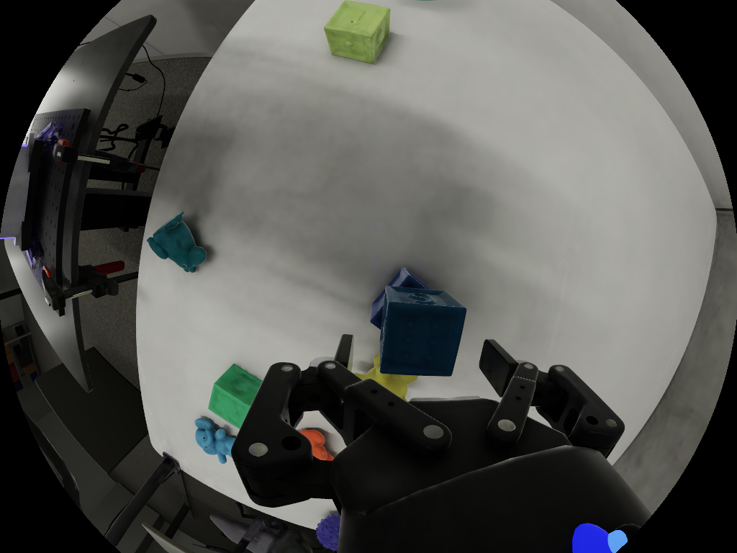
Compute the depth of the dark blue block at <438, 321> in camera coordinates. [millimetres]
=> 167 mm
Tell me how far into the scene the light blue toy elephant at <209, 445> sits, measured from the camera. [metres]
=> 0.290 m
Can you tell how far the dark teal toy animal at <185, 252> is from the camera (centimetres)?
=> 24.0 cm
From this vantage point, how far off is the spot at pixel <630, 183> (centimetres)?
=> 22.8 cm
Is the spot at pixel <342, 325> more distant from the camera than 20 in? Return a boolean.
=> false
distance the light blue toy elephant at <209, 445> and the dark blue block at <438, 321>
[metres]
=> 0.406 m
